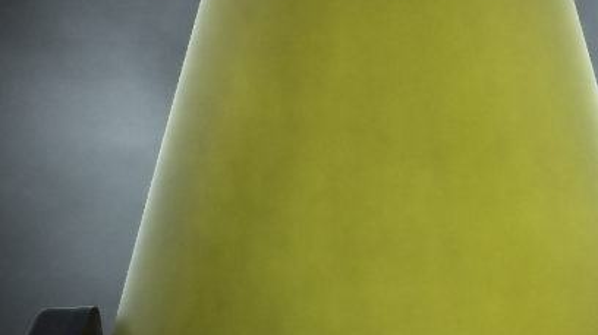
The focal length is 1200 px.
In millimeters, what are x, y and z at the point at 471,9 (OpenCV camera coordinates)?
(21, -19, 145)

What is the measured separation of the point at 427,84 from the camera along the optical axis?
0.447 ft

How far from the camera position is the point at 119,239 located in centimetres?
21.8

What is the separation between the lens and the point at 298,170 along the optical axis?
0.132 meters

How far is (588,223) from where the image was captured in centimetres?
13.4

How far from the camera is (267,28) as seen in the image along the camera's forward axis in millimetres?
147

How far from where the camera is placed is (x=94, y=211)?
21.7 cm

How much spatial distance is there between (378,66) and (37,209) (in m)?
0.100

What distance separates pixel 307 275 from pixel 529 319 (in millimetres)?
23

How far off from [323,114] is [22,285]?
104mm

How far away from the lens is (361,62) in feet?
0.455

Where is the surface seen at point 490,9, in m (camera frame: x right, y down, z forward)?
(0.023, -0.019, 0.146)

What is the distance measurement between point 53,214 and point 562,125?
0.109 metres

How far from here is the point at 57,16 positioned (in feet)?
0.699

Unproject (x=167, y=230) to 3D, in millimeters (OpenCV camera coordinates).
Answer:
(-15, 7, 140)

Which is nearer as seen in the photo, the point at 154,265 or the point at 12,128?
the point at 154,265

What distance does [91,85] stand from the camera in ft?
0.702

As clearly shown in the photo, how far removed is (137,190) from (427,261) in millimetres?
103
